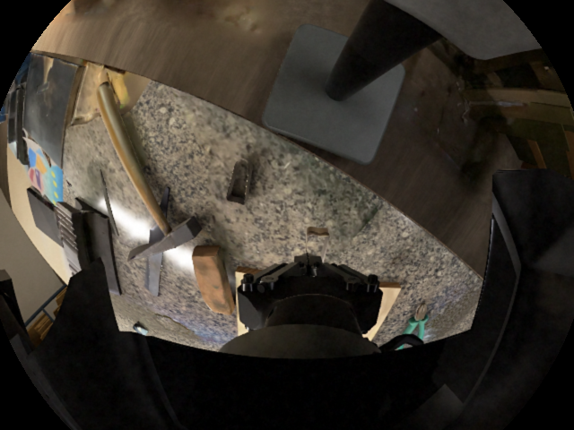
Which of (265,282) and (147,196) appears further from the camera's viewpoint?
(147,196)

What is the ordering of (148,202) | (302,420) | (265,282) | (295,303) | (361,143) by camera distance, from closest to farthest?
(302,420), (295,303), (265,282), (148,202), (361,143)

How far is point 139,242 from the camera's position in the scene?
31.6cm

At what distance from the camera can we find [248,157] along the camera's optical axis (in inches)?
9.96

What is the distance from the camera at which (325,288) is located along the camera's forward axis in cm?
12.6

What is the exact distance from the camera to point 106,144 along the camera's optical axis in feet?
0.824

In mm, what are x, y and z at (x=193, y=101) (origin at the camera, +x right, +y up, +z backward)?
(-122, 148, -228)

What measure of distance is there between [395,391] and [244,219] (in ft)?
0.921

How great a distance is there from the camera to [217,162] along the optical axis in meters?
0.257

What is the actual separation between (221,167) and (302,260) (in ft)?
0.528

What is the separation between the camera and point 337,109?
843mm

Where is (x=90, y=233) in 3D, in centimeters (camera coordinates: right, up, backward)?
(-40.3, -3.8, -29.5)

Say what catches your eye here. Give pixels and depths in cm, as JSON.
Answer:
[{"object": "flat metal strip", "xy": [153, 268], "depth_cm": 32.9}, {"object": "dark grey plate", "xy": [58, 146], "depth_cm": 24.6}, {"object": "brown block", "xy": [213, 261], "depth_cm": 27.9}, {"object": "thin dark strip", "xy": [108, 208], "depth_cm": 29.1}, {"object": "hammer", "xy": [143, 187], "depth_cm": 25.0}]

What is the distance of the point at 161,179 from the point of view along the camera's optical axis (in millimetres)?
270

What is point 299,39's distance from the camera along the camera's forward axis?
28.53 inches

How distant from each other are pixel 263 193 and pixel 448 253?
12.86 inches

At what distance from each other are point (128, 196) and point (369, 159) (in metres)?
0.941
